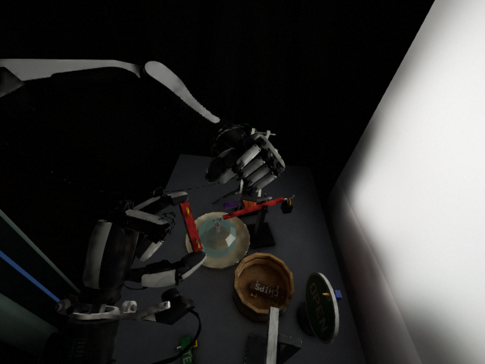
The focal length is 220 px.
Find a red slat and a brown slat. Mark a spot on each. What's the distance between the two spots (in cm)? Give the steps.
Red slat: at (196, 247), depth ~ 37.0 cm
Brown slat: at (271, 292), depth ~ 55.5 cm
Difference in the image plane ~ 22.5 cm
Depth difference = 55.5 - 37.0 = 18.5 cm
Distance = sqrt(difference in the image plane**2 + depth difference**2) = sqrt(22.5**2 + 18.5**2) = 29.1 cm
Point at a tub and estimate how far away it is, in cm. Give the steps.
Location: (245, 303)
Edges: (243, 315), (280, 259)
Size in pixels = sqrt((280 - 243)**2 + (315 - 259)**2) = 67 px
True size ~ 16.1 cm
Distance from the camera = focal length * true size / size in pixels = 220 * 16.1 / 67 = 52.9 cm
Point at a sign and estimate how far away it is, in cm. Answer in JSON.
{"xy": [324, 328], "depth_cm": 46.1}
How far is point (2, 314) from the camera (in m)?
0.498
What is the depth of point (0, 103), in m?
0.247
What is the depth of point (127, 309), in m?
0.271
